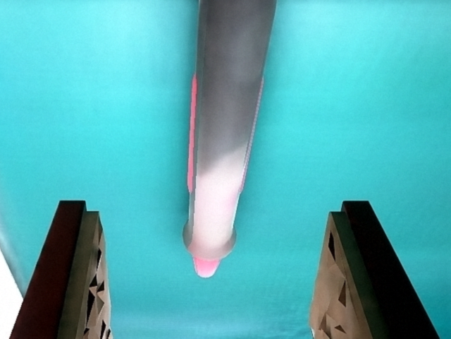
Q: How far is the red-tipped multimeter probe at (216, 125) laterally from where the fingertips are? Report lengths in centimeters.
A: right 0.2 centimetres
Q: Does pixel (25, 135) sit on the left-hand side of the gripper in this picture? Yes or no?
A: yes
Q: Is pixel (139, 326) positioned less than 8 centimetres from the arm's fingertips? Yes or no?
A: no
Q: Measure how far pixel (158, 15) is from the gripper's fingertips. Report lengths in centimeters.
A: about 4.5 centimetres
Q: How much more forward travel do the fingers need to be level with the red-tipped multimeter probe at (216, 125)? Report lengths in centimeters.
A: about 3.0 centimetres
Q: how much further forward from the gripper tips to pixel (25, 135)
Report lengths in centimeters.
A: about 4.9 centimetres
